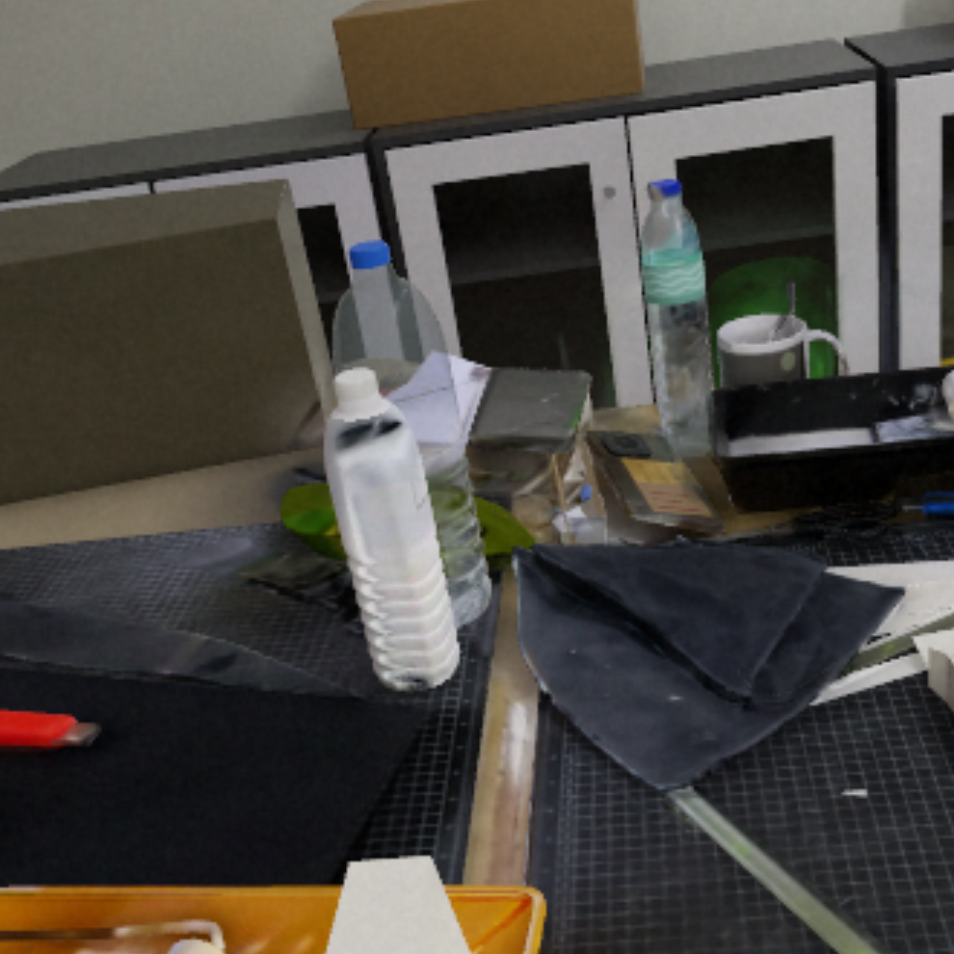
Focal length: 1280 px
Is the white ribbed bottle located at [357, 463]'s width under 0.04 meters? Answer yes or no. no
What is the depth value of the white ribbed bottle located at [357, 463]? It's about 0.815 meters away.
